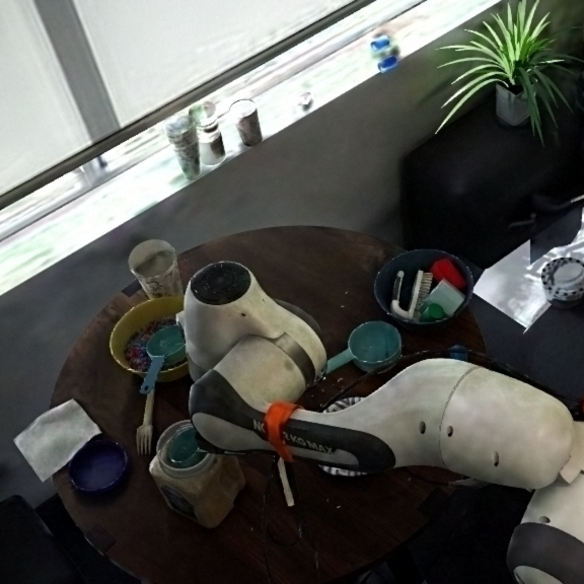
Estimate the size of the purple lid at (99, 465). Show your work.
True size ≈ 9.4 cm
Edges: (71, 480), (125, 453)
Apparent size = √((125 - 71)² + (480 - 453)²) = 60 px
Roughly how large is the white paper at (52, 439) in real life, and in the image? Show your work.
True size ≈ 12.2 cm
Edges: (27, 461), (85, 412)
Apparent size = √((85 - 27)² + (461 - 412)²) = 76 px
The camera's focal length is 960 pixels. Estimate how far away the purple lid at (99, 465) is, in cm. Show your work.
Depth = focal length · true size / apparent size = 960 · 9.4 / 60 = 150.4 cm
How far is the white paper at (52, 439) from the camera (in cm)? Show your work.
Depth = focal length · true size / apparent size = 960 · 12.2 / 76 = 154.1 cm
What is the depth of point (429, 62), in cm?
264.9
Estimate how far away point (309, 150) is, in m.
2.53
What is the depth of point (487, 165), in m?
2.67
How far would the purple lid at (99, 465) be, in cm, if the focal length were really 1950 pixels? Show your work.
Depth = focal length · true size / apparent size = 1950 · 9.4 / 60 = 305.5 cm
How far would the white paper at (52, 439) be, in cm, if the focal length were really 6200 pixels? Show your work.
Depth = focal length · true size / apparent size = 6200 · 12.2 / 76 = 995.3 cm
